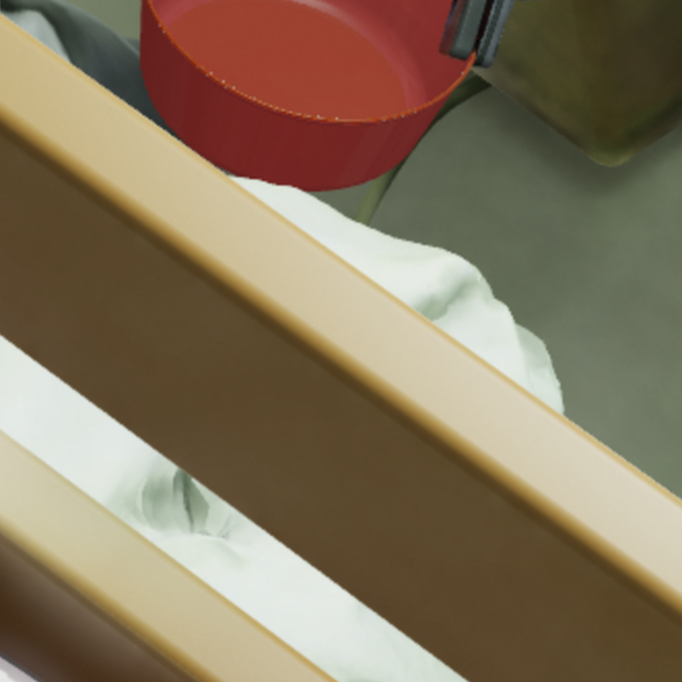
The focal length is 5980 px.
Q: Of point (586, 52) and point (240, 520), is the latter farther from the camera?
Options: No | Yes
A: No
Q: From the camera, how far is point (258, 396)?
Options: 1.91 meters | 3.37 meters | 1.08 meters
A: 1.08 meters
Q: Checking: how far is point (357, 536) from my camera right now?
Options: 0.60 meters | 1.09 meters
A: 1.09 meters
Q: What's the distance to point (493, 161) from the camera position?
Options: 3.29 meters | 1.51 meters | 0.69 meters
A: 3.29 meters
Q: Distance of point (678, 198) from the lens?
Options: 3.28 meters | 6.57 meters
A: 3.28 meters
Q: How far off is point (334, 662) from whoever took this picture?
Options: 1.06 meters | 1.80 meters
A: 1.80 meters
